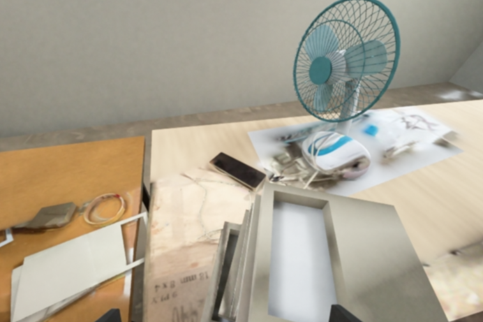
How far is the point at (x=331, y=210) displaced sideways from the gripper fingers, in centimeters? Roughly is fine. Should be 10 centimeters to the right.
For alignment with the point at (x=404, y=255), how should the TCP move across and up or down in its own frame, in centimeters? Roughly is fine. It's 14 centimeters to the right and 2 centimeters down.
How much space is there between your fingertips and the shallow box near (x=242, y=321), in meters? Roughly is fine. 0.07 meters from the fingertips.
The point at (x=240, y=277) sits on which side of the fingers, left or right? Right!
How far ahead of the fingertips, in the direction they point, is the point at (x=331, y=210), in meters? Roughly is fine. It's 0.10 meters.
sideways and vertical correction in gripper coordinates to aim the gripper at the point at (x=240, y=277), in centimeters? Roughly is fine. The in-plane displacement from the gripper axis to the point at (x=240, y=277) amounts to 1 centimeter to the right and 7 centimeters down.
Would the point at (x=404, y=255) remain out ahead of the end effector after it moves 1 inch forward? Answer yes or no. Yes
